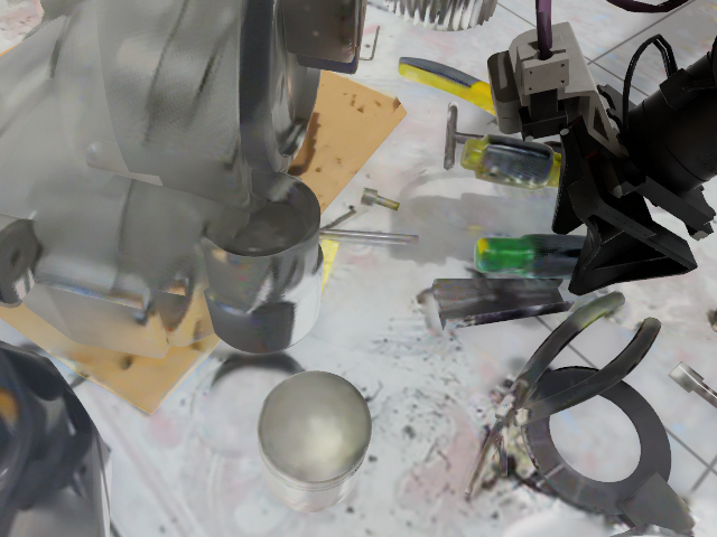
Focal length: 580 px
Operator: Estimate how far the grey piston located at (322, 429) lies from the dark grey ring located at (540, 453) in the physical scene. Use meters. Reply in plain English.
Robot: About 0.148 m.
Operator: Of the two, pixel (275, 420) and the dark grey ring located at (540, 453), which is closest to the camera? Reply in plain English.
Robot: Pixel (275, 420), by the look of it.
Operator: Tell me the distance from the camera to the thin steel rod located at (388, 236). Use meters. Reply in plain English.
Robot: It's about 0.432 m away.
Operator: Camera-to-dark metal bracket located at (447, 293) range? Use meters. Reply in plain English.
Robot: The dark metal bracket located at (447, 293) sits about 0.413 m away.
